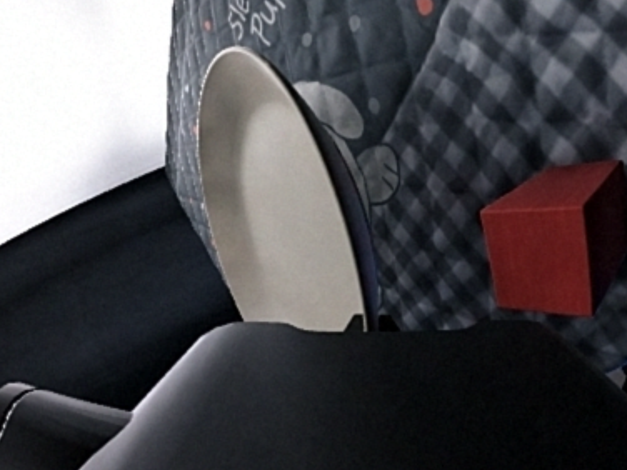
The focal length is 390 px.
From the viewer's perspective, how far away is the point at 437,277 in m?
0.205

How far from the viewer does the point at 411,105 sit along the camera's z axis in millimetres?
179

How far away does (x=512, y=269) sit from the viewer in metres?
0.101

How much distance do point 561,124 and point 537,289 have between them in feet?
0.229

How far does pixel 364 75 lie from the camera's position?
0.196 meters

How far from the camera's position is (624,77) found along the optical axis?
95 millimetres

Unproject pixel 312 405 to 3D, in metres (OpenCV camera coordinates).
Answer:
(0.000, 0.012, 0.025)

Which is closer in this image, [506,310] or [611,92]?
[611,92]

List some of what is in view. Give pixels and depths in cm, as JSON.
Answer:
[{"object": "red block", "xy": [556, 255], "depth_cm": 8.8}, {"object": "cream plate", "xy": [247, 157], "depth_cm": 24.2}]

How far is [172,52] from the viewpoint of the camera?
41.2 centimetres

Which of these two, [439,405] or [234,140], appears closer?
[439,405]

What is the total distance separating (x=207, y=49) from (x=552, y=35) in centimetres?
30.6

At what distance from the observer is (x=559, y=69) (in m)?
0.113

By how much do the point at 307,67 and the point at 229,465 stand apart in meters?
0.239

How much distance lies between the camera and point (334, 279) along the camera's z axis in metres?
0.185

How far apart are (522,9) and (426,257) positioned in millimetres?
135

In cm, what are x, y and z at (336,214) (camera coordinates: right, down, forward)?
(0.9, -0.9, 16.5)

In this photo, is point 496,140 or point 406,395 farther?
point 496,140
